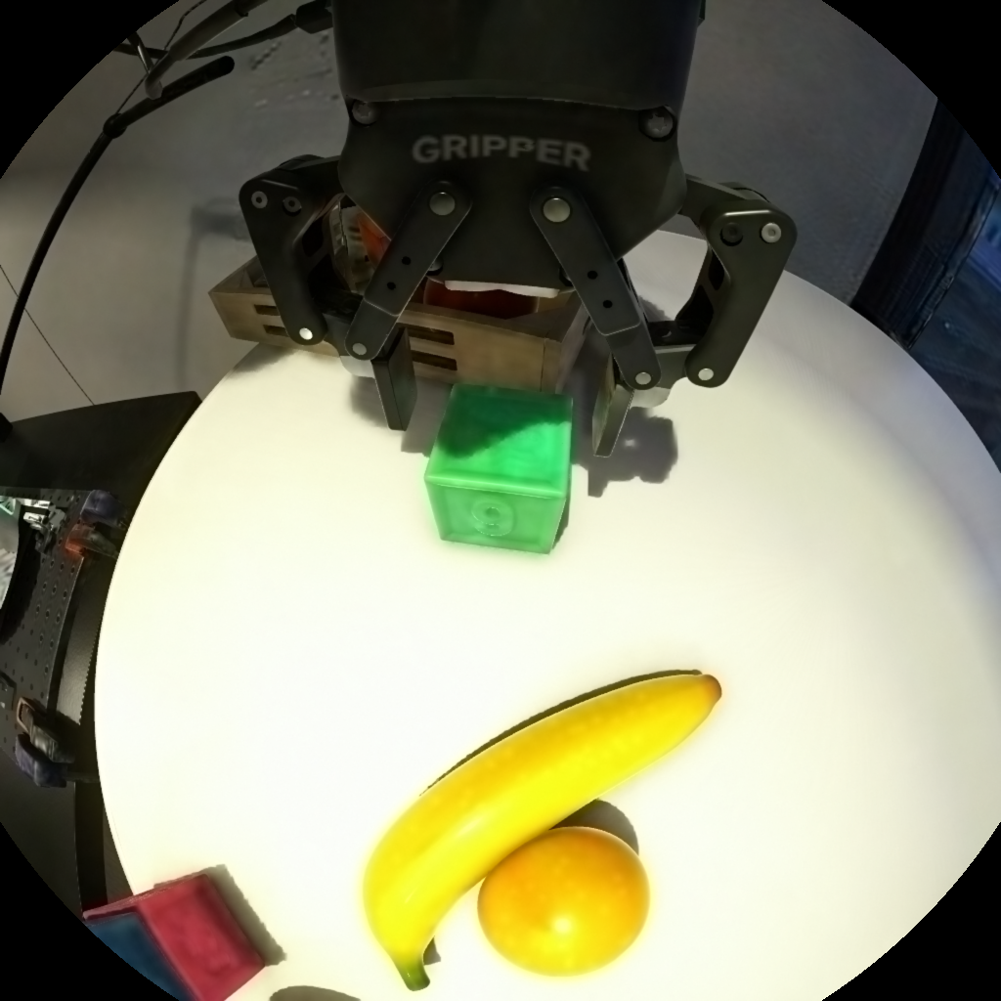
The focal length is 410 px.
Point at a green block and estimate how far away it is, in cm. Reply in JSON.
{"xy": [484, 462], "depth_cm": 15.7}
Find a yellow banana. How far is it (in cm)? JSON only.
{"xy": [630, 734], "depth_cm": 12.2}
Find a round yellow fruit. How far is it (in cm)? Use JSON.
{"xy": [537, 892], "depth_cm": 8.1}
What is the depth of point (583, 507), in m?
0.209
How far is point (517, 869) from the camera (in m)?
0.091
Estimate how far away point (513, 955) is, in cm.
6.9
